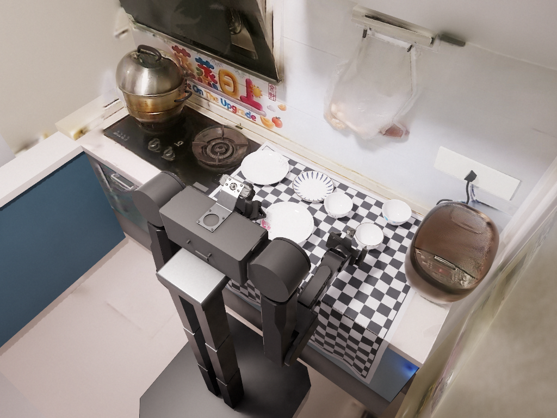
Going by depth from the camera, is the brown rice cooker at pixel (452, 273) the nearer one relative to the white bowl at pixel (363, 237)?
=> yes
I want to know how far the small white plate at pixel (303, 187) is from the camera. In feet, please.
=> 5.8 feet
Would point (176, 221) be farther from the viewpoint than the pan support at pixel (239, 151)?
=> no
